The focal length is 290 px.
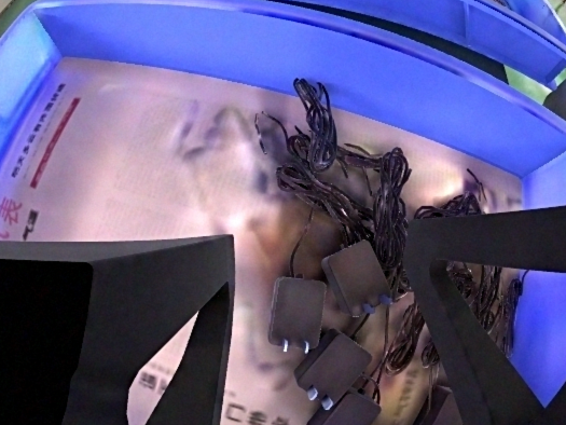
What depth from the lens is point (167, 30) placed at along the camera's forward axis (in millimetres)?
207

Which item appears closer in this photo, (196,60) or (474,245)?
(474,245)

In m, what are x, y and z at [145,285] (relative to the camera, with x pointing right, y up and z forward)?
(-0.011, -0.006, 0.021)

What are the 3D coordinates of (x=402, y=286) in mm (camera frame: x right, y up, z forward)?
(92, -58, 206)

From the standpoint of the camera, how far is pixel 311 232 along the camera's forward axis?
22.3 centimetres

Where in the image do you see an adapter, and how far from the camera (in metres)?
[300,318], 0.181 metres

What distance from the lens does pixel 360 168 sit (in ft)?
0.78

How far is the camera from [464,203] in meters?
0.24

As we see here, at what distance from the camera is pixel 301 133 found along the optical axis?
0.792ft

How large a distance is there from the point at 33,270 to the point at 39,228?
10.81 inches

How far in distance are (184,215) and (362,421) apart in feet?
0.68

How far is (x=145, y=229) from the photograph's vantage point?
8.46 inches

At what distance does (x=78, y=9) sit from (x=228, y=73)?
177 mm

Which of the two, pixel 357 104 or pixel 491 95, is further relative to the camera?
pixel 357 104

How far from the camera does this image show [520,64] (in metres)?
0.28

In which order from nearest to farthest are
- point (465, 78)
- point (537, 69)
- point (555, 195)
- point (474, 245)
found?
point (474, 245)
point (465, 78)
point (555, 195)
point (537, 69)

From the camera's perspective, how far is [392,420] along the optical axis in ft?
0.62

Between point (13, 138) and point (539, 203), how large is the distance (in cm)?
58.4
